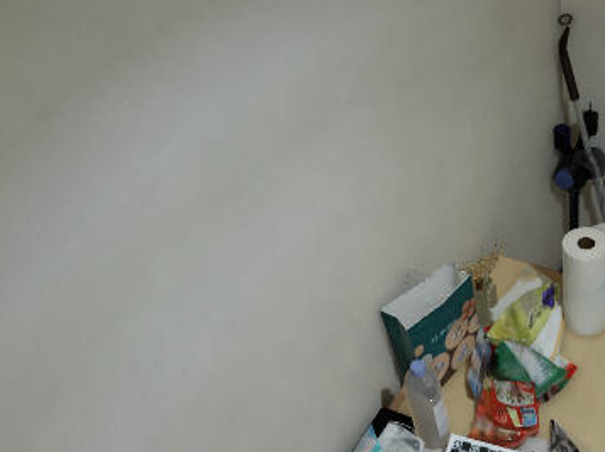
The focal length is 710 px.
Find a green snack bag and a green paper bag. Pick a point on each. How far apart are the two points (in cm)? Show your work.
Green snack bag: at (514, 361), depth ≈ 169.0 cm
Green paper bag: at (448, 337), depth ≈ 167.8 cm
Gap in the image plane ≈ 17.0 cm
Depth gap = 169.0 − 167.8 = 1.2 cm
Distance = √(gap in the image plane² + depth gap²) = √(17.0² + 1.2²) = 17.0 cm
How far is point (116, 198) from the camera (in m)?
0.951
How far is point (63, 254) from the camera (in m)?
0.903
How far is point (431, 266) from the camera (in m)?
1.818
